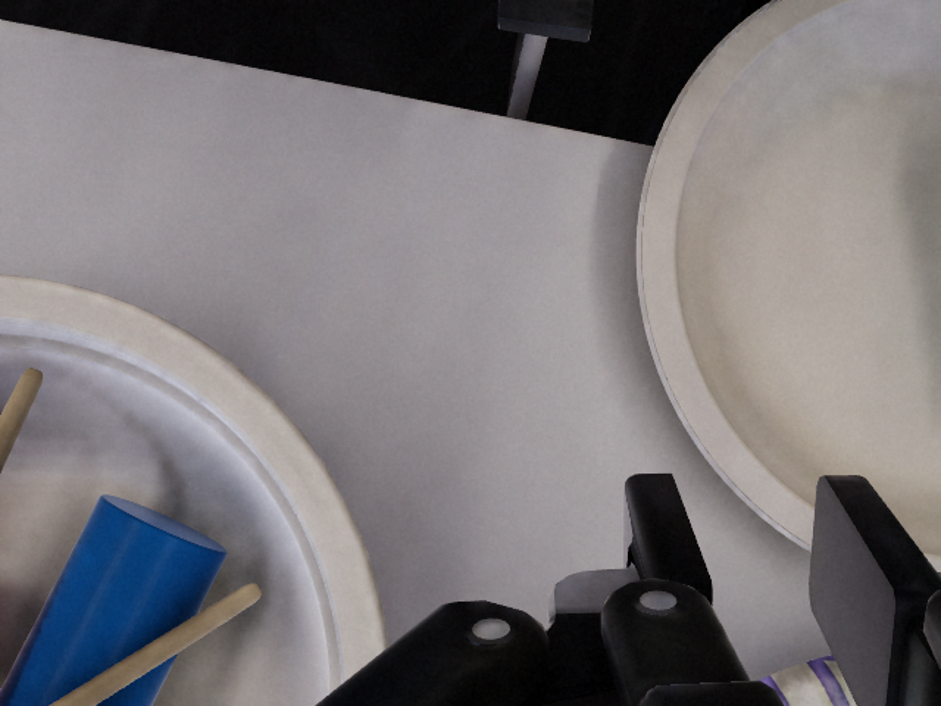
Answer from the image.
Euclidean distance to pixel (657, 199) from fingertips = 10.8 cm
wrist cam up-down from the gripper's centerline to pixel (8, 78) = Up by 5.9 cm
pixel (8, 78) lateral offset from jaws = Left by 15.8 cm
pixel (3, 459) distance (gripper tips) = 13.6 cm
end effector advance needed to reach pixel (8, 78) = 12.2 cm
